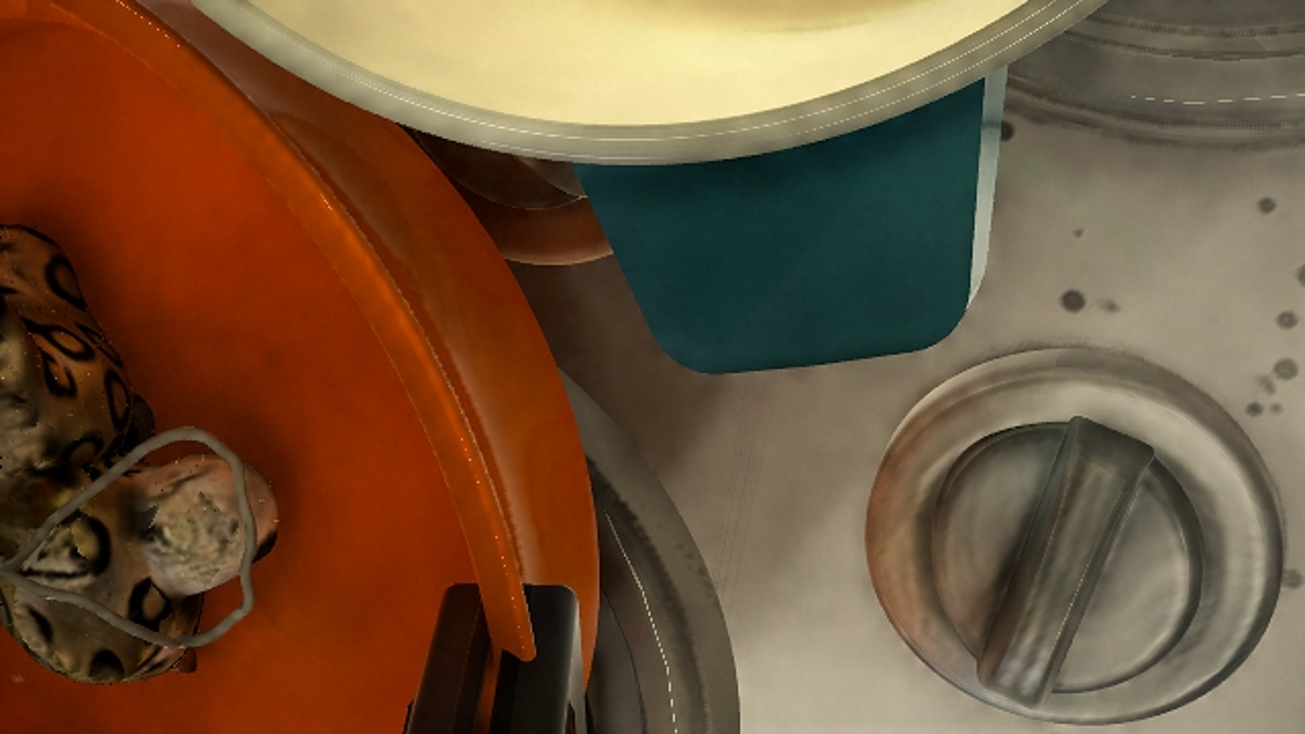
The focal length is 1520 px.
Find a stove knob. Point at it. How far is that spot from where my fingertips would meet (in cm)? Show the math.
Where the fingertips would meet: pixel (514, 665), depth ≈ 16.6 cm
Stove knob: pixel (1095, 537), depth ≈ 18.2 cm
Ahead = object depth - fingertip depth = 18.2 - 16.6 = 1.6 cm
Right of the fingertips ≈ 6.8 cm
Down from the fingertips ≈ -1.2 cm
Straight-line distance = √(ahead² + right² + down²) = √(1.6² + 6.8² + (-1.2)²) = 7.1 cm
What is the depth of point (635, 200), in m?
0.125
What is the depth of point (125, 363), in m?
0.214
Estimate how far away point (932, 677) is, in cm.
21.6
